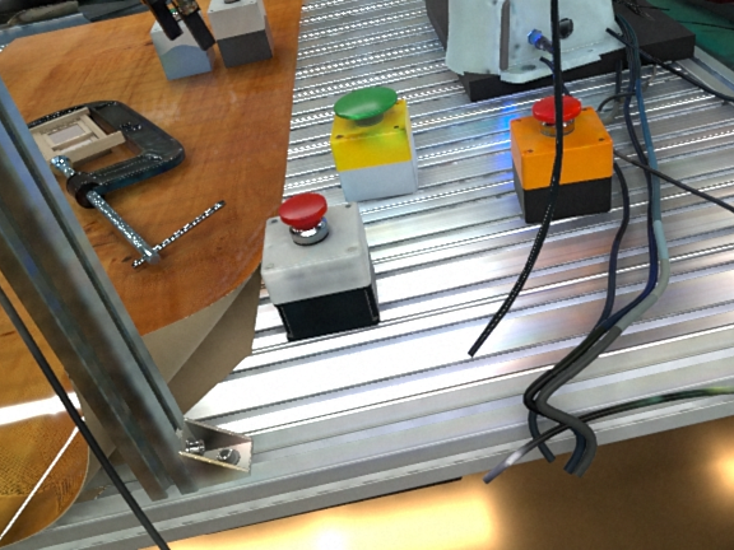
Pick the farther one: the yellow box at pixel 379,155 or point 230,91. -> point 230,91
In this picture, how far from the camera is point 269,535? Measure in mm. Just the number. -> 1238
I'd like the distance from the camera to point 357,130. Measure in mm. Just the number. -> 621
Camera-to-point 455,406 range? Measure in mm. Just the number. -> 427
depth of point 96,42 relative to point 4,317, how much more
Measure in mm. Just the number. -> 663
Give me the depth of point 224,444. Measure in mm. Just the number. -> 436
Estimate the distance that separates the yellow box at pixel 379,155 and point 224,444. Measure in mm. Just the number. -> 302
